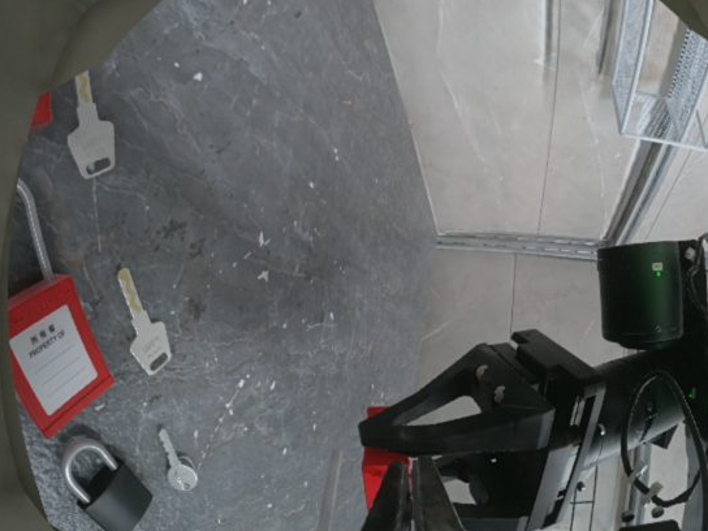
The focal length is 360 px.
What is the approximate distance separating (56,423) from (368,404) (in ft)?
1.285

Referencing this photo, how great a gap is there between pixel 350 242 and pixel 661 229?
0.678 meters

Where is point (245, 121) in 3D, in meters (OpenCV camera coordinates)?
(-0.070, -0.089, 0.209)

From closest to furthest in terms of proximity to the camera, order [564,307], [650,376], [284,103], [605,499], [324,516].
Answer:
[324,516]
[650,376]
[284,103]
[605,499]
[564,307]

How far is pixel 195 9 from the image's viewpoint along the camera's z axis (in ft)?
0.499

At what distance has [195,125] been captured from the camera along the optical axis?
173 millimetres

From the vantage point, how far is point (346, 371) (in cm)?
37.4

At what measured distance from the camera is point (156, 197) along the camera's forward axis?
0.515ft

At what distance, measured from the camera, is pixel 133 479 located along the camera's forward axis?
12.5 cm

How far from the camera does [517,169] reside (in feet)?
1.928

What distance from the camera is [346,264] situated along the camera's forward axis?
364 millimetres

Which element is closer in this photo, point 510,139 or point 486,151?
point 510,139

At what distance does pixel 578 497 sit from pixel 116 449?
0.730 meters

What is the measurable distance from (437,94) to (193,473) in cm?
53.3

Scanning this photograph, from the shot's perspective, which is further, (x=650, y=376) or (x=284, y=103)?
(x=284, y=103)

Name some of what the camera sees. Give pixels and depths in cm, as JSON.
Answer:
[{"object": "white wire basket", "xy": [687, 120], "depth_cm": 24.8}, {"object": "black padlock", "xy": [108, 488], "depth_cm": 11.0}]

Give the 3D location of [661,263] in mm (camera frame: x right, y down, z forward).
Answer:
(166, -3, 146)

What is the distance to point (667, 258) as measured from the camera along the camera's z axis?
0.145 meters
